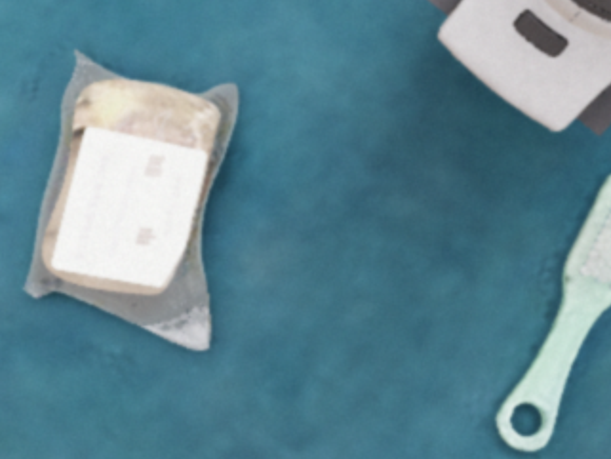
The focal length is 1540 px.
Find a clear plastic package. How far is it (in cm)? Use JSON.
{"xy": [141, 254], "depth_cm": 82.8}
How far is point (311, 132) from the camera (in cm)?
86.8
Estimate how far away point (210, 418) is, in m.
0.848
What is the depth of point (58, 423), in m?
0.853
